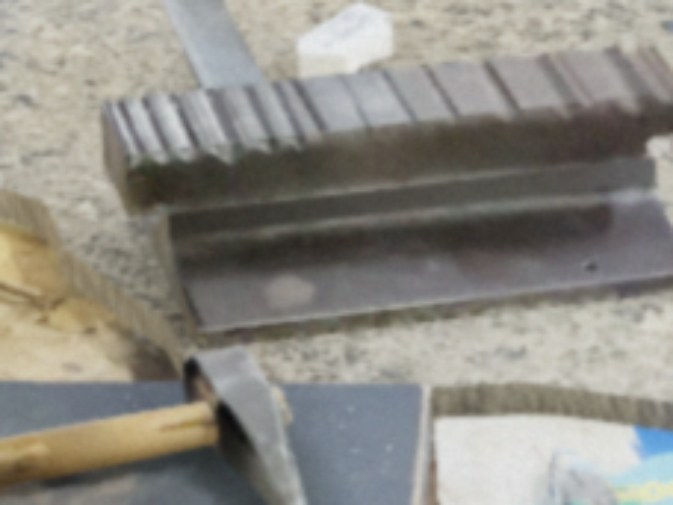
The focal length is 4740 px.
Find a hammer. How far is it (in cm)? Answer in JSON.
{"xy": [216, 406], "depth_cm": 165.3}
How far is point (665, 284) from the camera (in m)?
1.786
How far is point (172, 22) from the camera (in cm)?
207.2
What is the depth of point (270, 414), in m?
1.642
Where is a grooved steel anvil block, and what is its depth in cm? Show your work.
Pixel: (556, 196)
Edge pixels: (141, 226), (654, 165)
Apparent size = √((654 - 141)² + (226 - 165)²) = 517 px
True size ≈ 19.9 cm
Depth = focal length × true size / apparent size = 4740 × 19.9 / 517 = 182.4 cm
